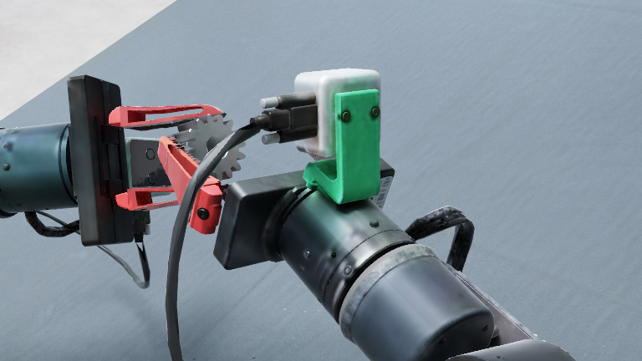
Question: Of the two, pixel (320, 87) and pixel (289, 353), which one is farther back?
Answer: pixel (289, 353)

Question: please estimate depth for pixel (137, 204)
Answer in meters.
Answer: 0.513 meters

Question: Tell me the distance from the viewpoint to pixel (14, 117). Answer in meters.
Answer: 1.077 meters

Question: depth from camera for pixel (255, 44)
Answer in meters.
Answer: 1.043 meters

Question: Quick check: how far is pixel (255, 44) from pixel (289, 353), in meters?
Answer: 0.520 meters

